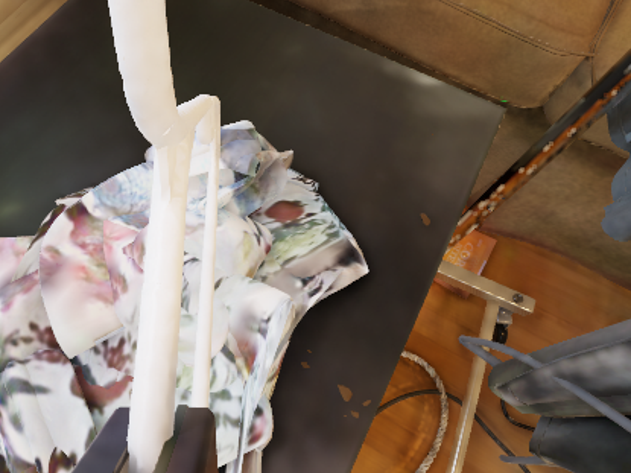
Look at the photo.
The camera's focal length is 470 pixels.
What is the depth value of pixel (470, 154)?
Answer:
21.1 inches
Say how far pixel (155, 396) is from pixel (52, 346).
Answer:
14.5 inches
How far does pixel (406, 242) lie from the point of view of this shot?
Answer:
19.2 inches
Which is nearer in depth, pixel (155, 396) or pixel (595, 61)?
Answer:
Pixel (155, 396)
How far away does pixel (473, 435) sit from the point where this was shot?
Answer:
34.7 inches
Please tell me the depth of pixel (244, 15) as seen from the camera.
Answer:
22.5 inches
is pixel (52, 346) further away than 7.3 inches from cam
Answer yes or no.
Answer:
Yes
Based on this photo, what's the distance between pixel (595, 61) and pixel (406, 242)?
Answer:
14.1 inches
